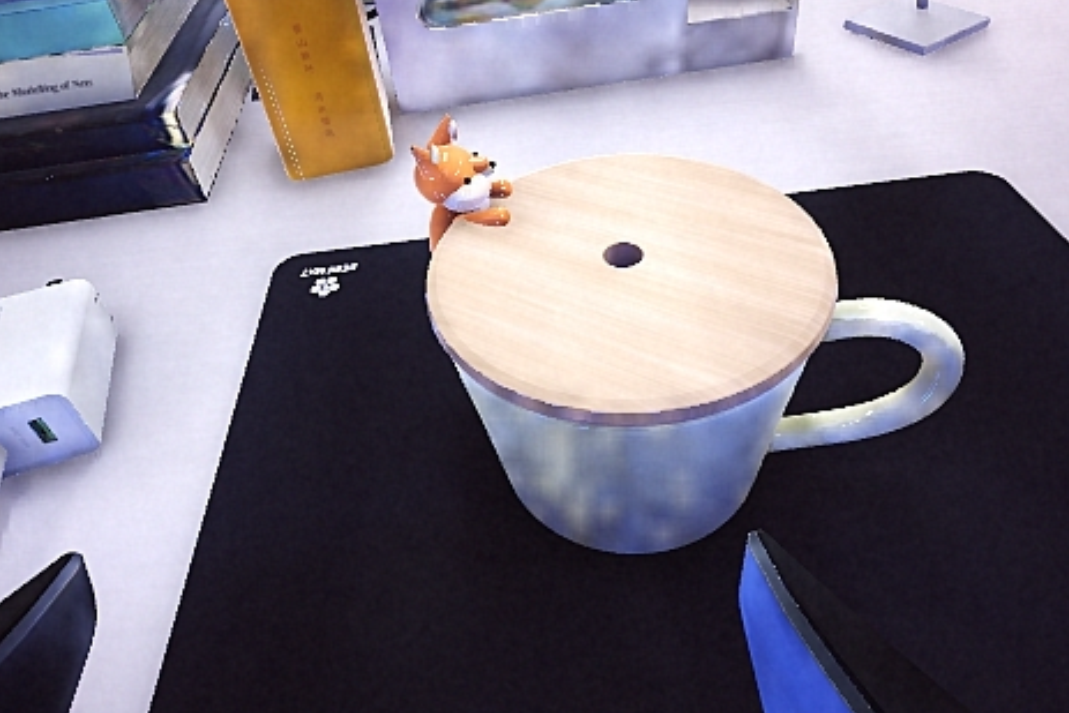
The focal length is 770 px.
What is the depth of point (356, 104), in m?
0.378
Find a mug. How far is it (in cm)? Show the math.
Position in the image: (686, 490)
Edge pixels: (503, 464), (950, 395)
Span in pixels = √((950 − 503)² + (464 − 395)²) = 452 px
True span ≈ 11.7 cm
Distance from the camera = focal length × true span / span in pixels = 770 × 11.7 / 452 = 19.9 cm
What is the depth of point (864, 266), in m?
0.297
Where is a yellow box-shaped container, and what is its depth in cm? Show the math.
Position in the image: (294, 54)
Edge pixels: (252, 74), (371, 39)
Span in pixels = √((371 − 252)² + (74 − 39)²) = 124 px
True span ≈ 5.8 cm
Distance from the camera = focal length × true span / span in pixels = 770 × 5.8 / 124 = 36.0 cm
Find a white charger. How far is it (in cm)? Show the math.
Position in the image: (63, 344)
Edge pixels: (8, 477), (37, 288)
Span in pixels = √((37 − 8)² + (477 − 288)²) = 191 px
True span ≈ 7.2 cm
Distance from the camera = focal length × true span / span in pixels = 770 × 7.2 / 191 = 29.0 cm
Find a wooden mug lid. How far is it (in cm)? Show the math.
Position in the image: (679, 312)
Edge pixels: (427, 290), (837, 290)
Span in pixels = 837 − 427 = 410 px
True span ≈ 9.9 cm
Distance from the camera = focal length × true span / span in pixels = 770 × 9.9 / 410 = 18.6 cm
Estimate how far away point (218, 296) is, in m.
0.333
